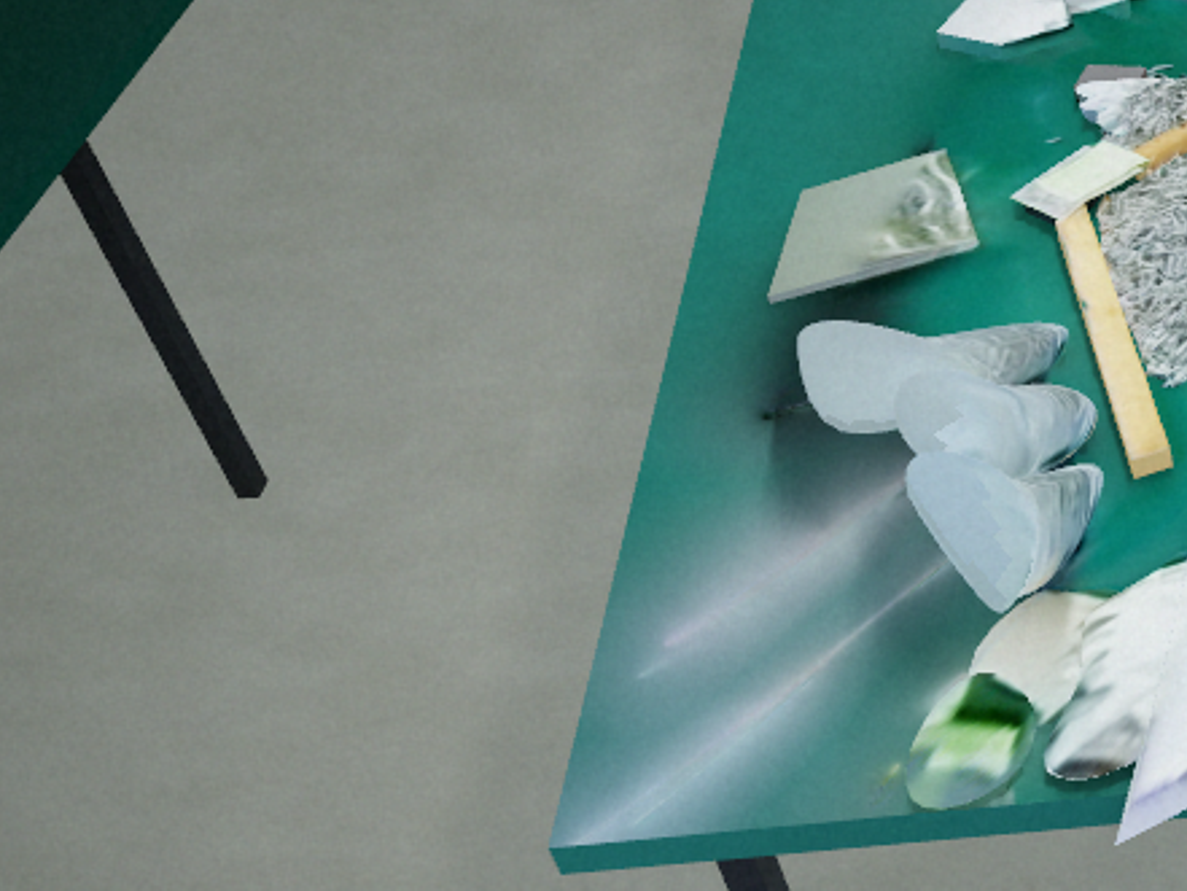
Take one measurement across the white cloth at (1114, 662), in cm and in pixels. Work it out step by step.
Physical span ≈ 6.8 cm
Edges: (1082, 652), (1159, 676)
Span in pixels = √((1159 − 1082)² + (676 − 652)²) = 81 px
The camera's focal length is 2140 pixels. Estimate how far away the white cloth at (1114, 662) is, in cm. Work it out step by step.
Depth = focal length × physical span ÷ span in pixels = 2140 × 6.8 ÷ 81 = 179.7 cm
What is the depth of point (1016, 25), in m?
2.506
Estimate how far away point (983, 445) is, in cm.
180.3
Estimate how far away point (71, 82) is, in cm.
307.9
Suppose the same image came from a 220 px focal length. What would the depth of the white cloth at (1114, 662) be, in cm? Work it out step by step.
Depth = focal length × physical span ÷ span in pixels = 220 × 6.8 ÷ 81 = 18.5 cm
